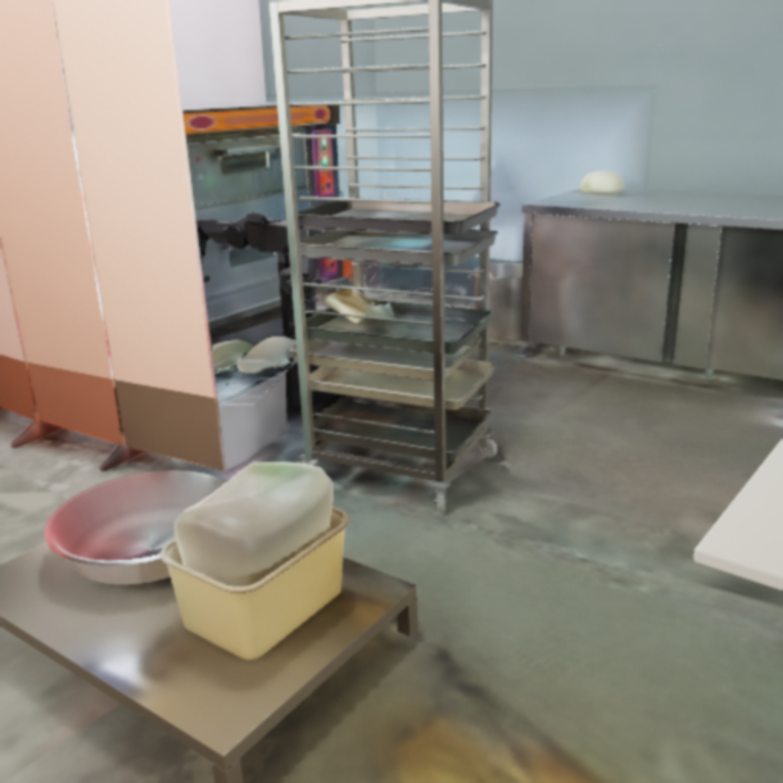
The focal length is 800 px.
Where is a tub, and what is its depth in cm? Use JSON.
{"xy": [239, 630], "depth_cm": 177.6}
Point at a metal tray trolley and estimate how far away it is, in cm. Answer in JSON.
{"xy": [346, 34], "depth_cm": 232.7}
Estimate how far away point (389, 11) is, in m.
2.625
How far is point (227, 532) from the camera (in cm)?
173.3
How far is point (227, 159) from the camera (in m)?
4.177
